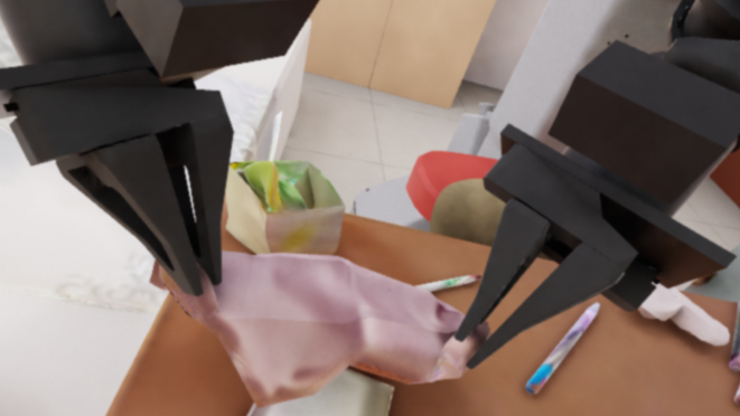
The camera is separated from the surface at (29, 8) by 0.143 meters.
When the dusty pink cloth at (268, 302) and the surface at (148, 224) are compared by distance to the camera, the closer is the surface at (148, 224).
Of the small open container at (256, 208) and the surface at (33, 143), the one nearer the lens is the surface at (33, 143).
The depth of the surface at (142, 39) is 0.109 meters.
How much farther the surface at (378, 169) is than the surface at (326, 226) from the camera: 1.582 meters.
